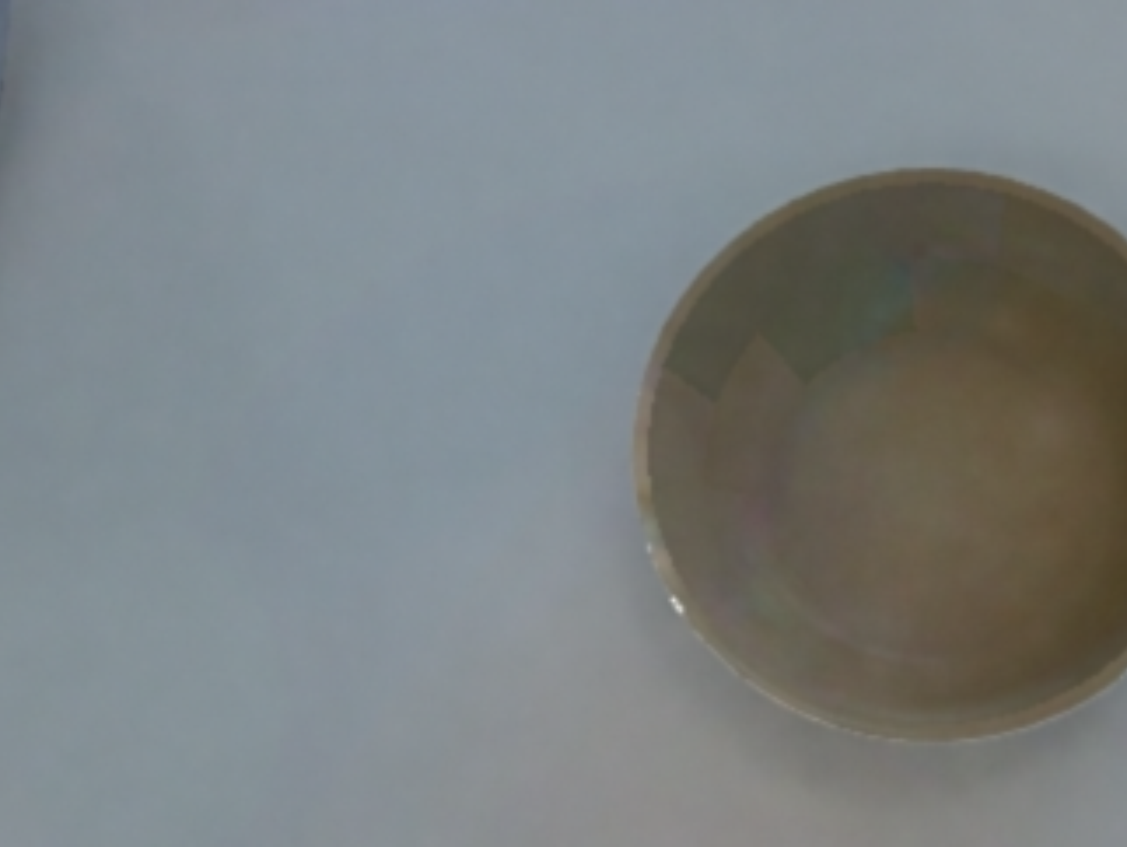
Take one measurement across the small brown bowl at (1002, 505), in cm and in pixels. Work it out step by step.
Physical size: about 11.8 cm
Edges: (931, 168), (931, 742)
Size in the image = 742 - 168 = 574 px
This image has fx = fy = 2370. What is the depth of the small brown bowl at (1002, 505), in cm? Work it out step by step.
Distance = focal length * physical size / size in the image = 2370 * 11.8 / 574 = 48.7 cm
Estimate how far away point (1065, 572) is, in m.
0.502
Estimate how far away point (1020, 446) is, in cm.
51.2
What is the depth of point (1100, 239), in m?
0.483
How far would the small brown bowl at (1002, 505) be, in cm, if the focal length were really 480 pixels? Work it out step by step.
Distance = focal length * physical size / size in the image = 480 * 11.8 / 574 = 9.9 cm
